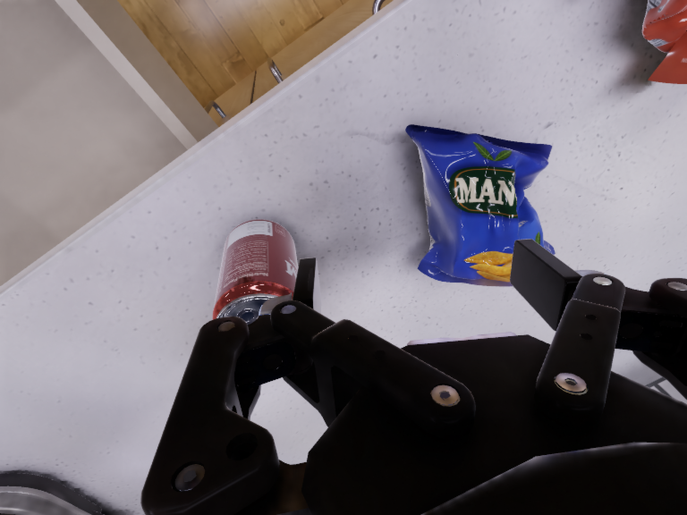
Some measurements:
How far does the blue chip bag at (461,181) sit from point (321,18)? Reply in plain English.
Best guess: 91.1 centimetres.
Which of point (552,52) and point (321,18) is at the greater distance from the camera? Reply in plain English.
Point (321,18), it's more distant.
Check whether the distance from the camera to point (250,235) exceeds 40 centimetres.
no
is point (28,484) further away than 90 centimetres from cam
no
